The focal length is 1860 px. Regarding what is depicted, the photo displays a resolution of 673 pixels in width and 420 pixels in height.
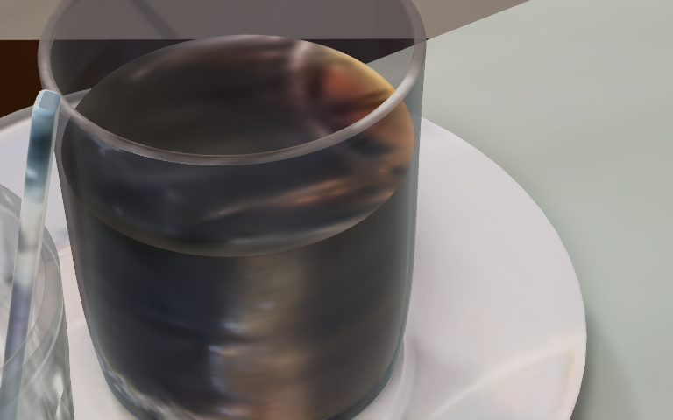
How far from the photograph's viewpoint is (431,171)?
0.49m

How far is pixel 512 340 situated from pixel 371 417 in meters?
0.04

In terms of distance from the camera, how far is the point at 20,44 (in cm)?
102.2

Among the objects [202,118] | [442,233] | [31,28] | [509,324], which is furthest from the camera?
[31,28]

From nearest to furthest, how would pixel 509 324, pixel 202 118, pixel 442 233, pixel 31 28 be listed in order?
pixel 202 118 < pixel 509 324 < pixel 442 233 < pixel 31 28

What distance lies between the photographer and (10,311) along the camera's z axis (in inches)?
11.00

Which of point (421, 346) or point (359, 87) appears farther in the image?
point (421, 346)

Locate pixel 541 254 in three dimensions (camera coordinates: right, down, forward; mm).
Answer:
(51, 11, 462)

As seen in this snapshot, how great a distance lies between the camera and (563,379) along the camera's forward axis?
1.410 feet

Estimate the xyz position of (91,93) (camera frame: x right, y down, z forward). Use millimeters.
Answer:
(-56, -27, 428)

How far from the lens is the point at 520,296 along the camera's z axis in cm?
45.3

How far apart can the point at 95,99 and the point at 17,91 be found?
0.58m

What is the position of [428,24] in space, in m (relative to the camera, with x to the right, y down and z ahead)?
(0.093, -0.187, 1.870)

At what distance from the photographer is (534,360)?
436 mm

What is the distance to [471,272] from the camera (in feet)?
1.53

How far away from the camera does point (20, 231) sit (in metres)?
0.27

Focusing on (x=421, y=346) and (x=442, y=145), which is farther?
(x=442, y=145)

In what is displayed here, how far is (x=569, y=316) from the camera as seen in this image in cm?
44.5

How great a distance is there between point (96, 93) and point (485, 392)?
0.372ft

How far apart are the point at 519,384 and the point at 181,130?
97 millimetres

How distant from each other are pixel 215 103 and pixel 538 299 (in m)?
0.09

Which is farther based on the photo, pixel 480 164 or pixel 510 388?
pixel 480 164

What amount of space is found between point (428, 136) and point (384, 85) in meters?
0.07
